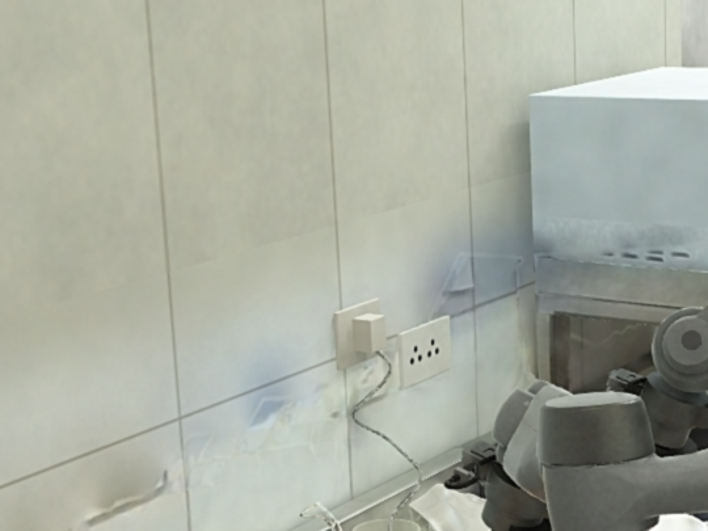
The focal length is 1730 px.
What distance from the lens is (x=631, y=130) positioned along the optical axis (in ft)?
7.546

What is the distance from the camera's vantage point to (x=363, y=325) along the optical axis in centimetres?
212.3

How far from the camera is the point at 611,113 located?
7.588 feet

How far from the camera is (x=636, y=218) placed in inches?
91.34

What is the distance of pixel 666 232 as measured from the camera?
2.297 meters

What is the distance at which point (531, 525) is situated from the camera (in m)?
1.754
